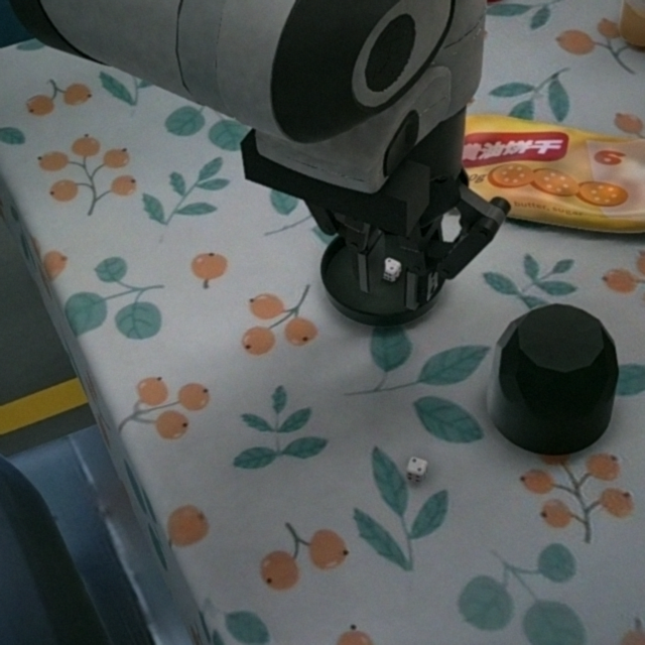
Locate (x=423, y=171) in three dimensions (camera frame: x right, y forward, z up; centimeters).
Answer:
(4.8, 56.7, 7.1)

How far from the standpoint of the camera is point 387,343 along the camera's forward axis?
2.554 ft

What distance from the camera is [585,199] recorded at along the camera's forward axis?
820 mm

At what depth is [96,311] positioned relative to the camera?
0.80m

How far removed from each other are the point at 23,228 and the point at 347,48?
49.7cm

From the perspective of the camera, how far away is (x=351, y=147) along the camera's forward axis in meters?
0.55

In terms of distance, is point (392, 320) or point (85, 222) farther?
point (85, 222)

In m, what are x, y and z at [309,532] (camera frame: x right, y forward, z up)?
(-0.007, 0.695, -0.121)

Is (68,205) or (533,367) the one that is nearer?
(533,367)

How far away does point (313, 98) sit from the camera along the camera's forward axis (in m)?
0.46

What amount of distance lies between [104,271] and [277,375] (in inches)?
5.93

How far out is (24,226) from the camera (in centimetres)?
87.4

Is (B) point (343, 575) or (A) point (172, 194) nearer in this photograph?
(B) point (343, 575)

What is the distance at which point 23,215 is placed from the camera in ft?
2.85

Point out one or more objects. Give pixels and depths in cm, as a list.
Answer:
- black container (565, 350): 68.6 cm
- die (415, 467): 70.7 cm

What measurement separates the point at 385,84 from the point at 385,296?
0.33 meters

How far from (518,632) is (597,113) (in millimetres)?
420

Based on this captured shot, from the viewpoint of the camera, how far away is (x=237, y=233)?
84.4cm
